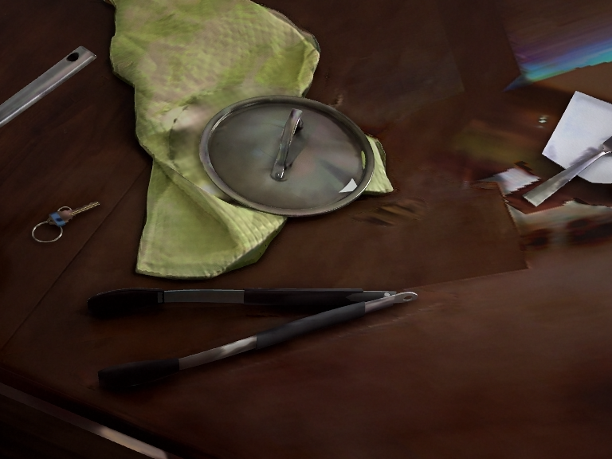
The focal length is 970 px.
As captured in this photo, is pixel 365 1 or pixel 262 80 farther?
pixel 365 1

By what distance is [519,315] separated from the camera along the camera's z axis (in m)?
0.94

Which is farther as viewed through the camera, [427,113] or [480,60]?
[480,60]

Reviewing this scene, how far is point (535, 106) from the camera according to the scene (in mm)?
1177

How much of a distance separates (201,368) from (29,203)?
0.912 ft

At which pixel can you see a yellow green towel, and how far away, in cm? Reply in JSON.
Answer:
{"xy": [194, 72], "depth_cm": 115.2}

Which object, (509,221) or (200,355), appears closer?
(200,355)

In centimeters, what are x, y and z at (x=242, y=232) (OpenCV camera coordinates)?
(-6.4, 0.3, 97.2)

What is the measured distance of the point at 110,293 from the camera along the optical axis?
2.924 ft

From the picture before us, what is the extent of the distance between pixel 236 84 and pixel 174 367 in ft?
1.36

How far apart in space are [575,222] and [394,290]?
231mm

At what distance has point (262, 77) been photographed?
3.783 ft

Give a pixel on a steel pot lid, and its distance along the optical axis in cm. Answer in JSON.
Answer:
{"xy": [308, 147], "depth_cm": 107.0}

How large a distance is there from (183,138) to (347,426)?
39.5 centimetres

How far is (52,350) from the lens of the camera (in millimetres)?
875

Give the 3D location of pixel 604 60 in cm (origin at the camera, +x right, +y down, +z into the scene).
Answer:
(38.8, -22.0, 125.5)

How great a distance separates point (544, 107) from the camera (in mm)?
1177

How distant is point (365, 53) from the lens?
1.23 meters

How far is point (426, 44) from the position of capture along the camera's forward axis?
4.111 feet
